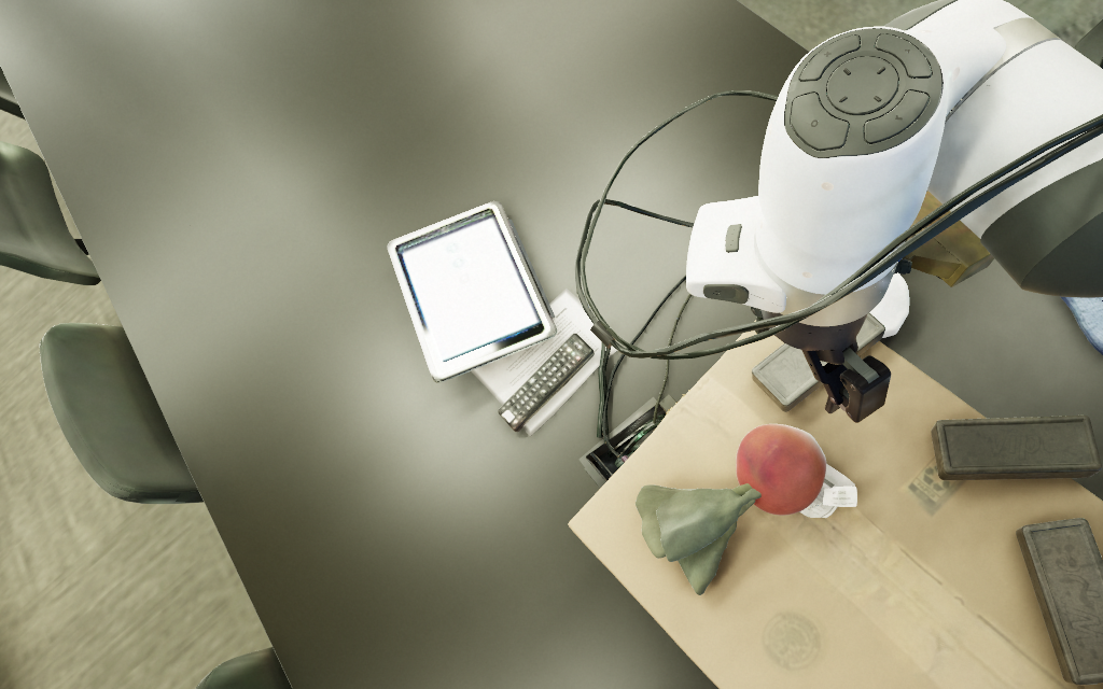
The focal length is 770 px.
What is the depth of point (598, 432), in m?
1.104
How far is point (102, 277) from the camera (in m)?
1.543
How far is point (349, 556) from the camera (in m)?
1.170
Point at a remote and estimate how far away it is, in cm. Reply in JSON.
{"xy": [540, 390], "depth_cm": 114.4}
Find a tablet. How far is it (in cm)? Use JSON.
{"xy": [443, 265], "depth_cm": 123.1}
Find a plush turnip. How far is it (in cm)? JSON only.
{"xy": [693, 534], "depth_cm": 72.1}
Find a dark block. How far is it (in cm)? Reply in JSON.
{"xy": [976, 454], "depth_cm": 69.2}
